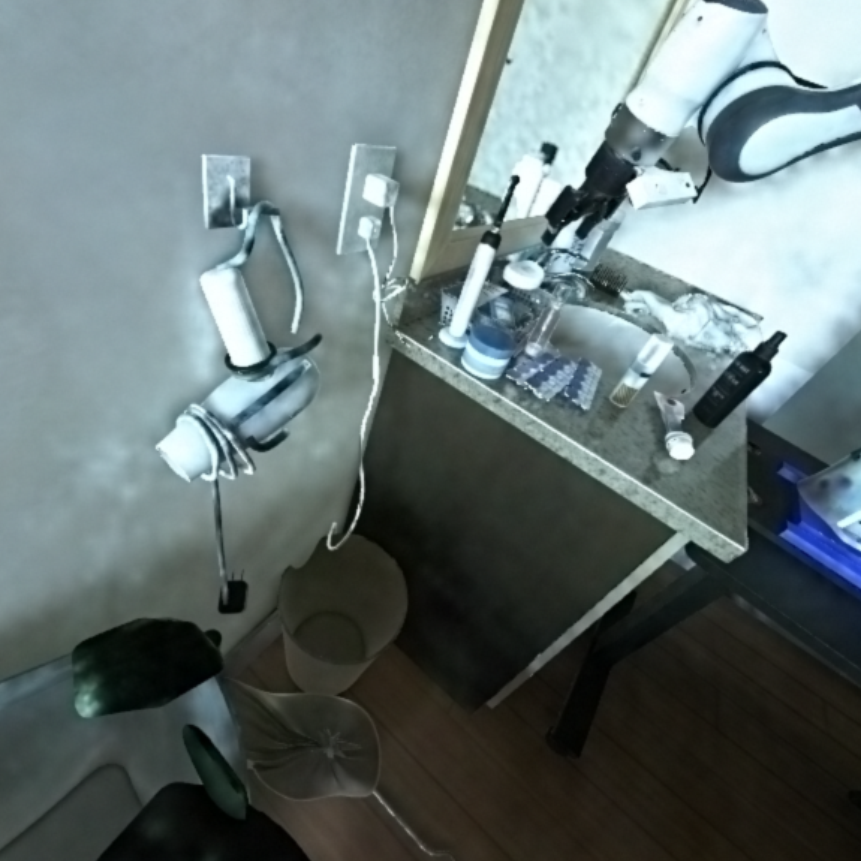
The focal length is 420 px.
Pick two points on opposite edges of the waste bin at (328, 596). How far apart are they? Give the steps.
Actual span ~ 27.0 cm
Edge pixels: (288, 566), (378, 655)
Span in the image = sqrt((378 - 288)**2 + (655 - 566)**2) = 127 px
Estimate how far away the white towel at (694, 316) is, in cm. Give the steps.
Actual span ~ 11.3 cm
Edge pixels: (686, 338), (703, 295)
Span in the image = sqrt((703 - 686)**2 + (338 - 295)**2) = 46 px
Depth = focal length * actual span / span in the image = 420 * 11.3 / 46 = 103.2 cm
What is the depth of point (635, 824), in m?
0.995
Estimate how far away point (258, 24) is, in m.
0.297
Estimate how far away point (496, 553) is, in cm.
79.1
